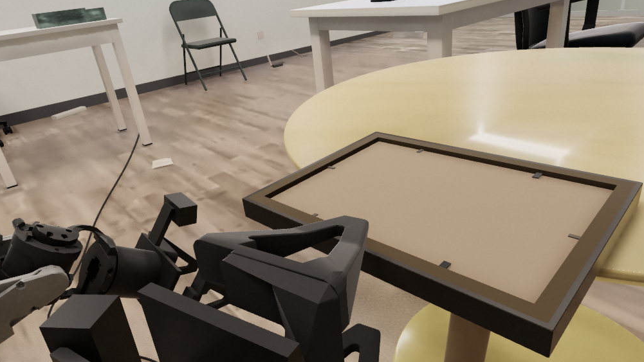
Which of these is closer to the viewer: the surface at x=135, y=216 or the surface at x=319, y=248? The surface at x=319, y=248.
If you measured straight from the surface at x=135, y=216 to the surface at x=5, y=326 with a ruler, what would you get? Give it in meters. About 1.608 metres.
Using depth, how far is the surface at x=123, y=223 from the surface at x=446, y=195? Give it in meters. About 1.836 metres.
